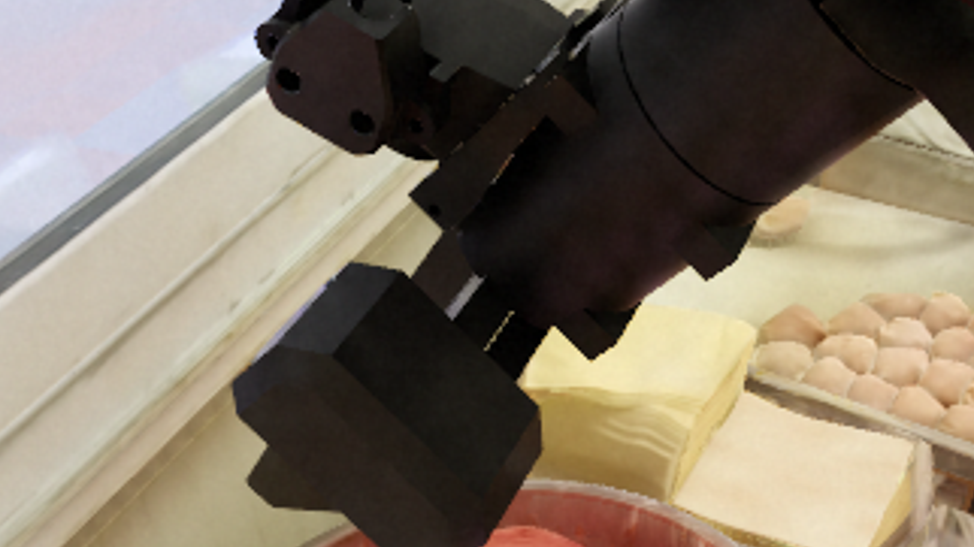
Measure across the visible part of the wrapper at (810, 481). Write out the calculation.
True size ≈ 9.2 cm
Opposite edges: (704, 450), (888, 504)
Size in pixels = √((888 - 704)² + (504 - 450)²) = 192 px
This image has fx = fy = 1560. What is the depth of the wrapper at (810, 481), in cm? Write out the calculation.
Depth = focal length × true size / size in pixels = 1560 × 9.2 / 192 = 74.7 cm
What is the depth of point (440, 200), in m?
0.361
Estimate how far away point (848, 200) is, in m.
1.014
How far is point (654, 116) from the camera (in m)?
0.331
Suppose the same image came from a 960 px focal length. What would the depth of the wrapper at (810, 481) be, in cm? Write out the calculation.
Depth = focal length × true size / size in pixels = 960 × 9.2 / 192 = 46.0 cm
